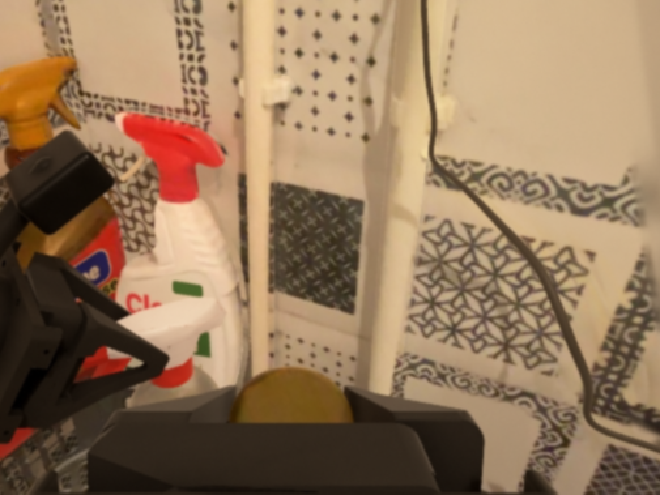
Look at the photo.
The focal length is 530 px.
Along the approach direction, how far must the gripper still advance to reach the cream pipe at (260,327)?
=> 21.3 centimeters
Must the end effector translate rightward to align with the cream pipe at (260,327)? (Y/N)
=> N
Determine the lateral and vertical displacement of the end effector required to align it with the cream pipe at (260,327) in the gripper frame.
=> left: 2.2 centimeters and down: 4.8 centimeters
